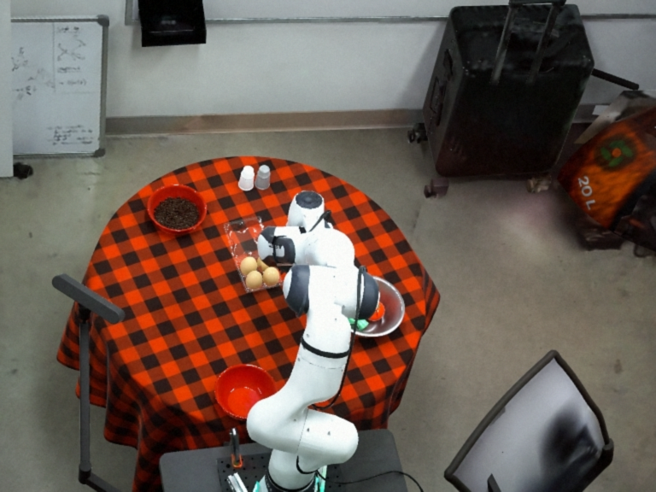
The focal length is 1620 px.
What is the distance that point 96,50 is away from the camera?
5.177 meters

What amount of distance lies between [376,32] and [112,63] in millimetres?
879

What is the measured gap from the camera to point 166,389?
4.151m

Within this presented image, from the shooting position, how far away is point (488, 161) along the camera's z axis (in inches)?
218.94

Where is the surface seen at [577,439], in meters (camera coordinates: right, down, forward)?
(0.651, 0.504, 4.213)

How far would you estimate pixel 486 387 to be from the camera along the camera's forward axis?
5.187 meters

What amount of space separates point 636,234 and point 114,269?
207.6 cm

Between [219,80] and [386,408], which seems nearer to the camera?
[386,408]

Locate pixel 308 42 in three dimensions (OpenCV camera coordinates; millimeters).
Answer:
(-64, -677, 5367)

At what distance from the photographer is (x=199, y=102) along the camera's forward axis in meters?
5.526

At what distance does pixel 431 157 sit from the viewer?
225.82 inches

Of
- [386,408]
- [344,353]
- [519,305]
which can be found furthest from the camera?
[519,305]

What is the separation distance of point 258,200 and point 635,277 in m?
1.611

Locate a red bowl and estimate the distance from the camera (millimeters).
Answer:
[178,191], 4494 millimeters

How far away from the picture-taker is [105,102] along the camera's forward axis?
17.504 ft

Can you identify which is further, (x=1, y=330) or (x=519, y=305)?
(x=519, y=305)

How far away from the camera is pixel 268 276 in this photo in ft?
14.240

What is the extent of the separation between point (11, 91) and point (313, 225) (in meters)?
1.510
